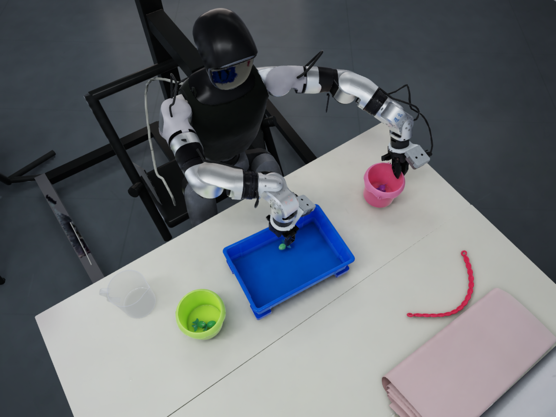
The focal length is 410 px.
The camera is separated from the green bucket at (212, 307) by 42.6 inches.
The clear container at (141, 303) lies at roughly 39.2 inches from the camera.
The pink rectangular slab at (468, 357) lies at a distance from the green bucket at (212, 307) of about 25.3 inches.
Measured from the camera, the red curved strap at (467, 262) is 45.4 inches away.
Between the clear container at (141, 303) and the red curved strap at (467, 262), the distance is 34.6 inches.
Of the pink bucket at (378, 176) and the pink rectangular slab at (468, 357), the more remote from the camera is the pink bucket.
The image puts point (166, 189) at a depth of 61.7 inches.
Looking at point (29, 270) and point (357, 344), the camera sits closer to point (357, 344).
